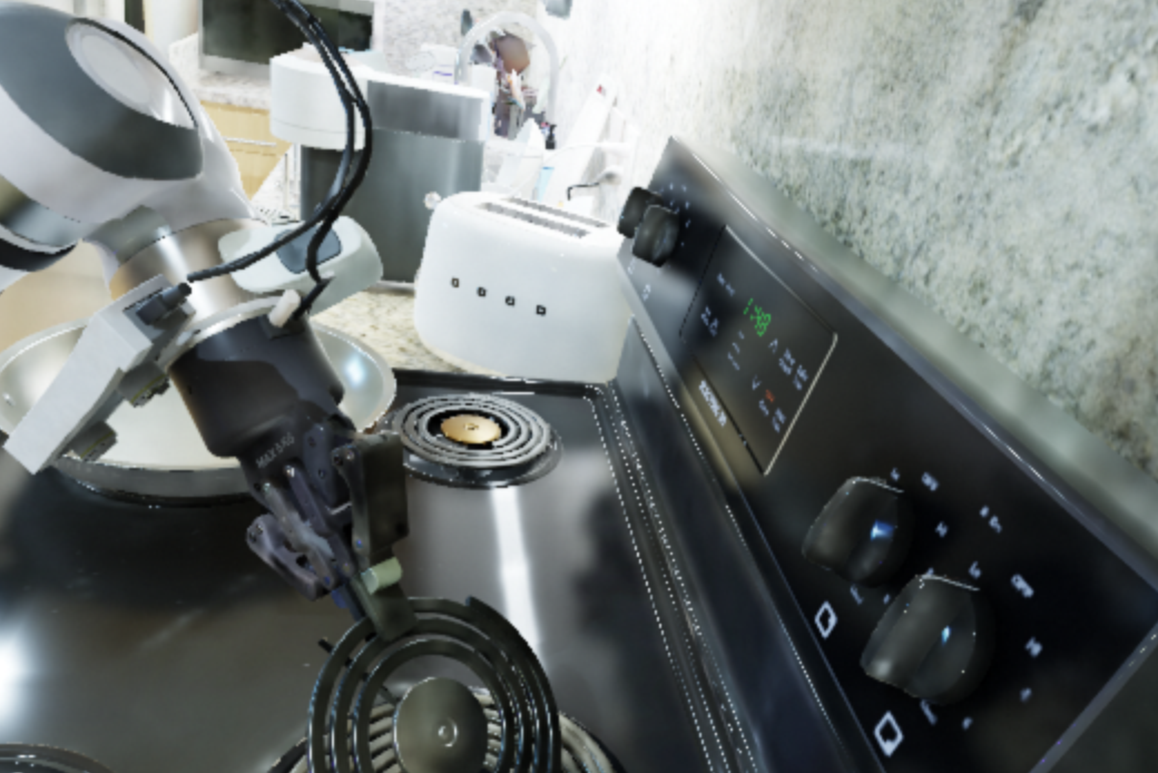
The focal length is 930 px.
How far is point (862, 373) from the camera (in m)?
0.49
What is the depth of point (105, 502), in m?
0.72
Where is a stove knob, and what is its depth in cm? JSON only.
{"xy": [856, 531], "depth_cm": 42.2}
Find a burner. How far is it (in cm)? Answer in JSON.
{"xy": [442, 740], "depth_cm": 47.6}
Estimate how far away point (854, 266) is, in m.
0.62
